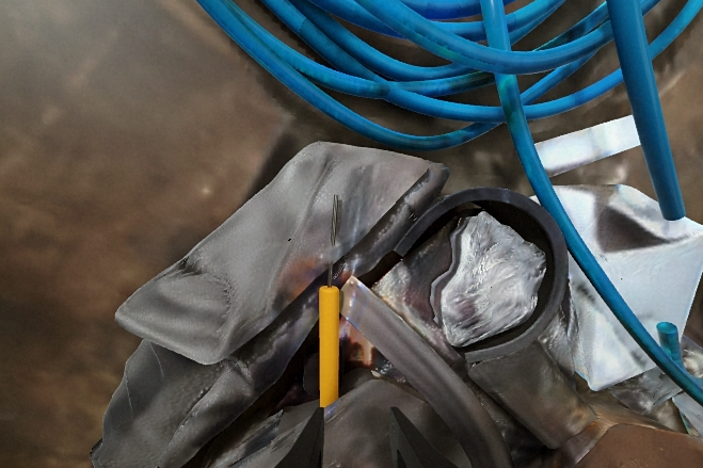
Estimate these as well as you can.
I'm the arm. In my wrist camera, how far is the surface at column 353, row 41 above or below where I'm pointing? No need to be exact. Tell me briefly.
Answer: 19 cm up.
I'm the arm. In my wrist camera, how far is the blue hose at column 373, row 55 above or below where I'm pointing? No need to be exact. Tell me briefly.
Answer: 18 cm up.
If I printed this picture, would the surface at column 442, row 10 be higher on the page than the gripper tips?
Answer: Yes.
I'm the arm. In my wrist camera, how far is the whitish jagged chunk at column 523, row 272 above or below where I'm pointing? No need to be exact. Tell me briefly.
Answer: 5 cm up.
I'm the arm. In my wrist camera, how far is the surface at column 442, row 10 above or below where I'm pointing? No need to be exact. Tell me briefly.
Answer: 20 cm up.
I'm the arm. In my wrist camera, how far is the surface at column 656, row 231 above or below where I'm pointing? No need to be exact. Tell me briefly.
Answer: 7 cm up.
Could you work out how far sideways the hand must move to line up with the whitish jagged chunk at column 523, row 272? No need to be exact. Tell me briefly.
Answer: Around 11 cm to the right.
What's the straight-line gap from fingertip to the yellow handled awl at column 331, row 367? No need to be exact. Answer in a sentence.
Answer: The gap is 4 cm.
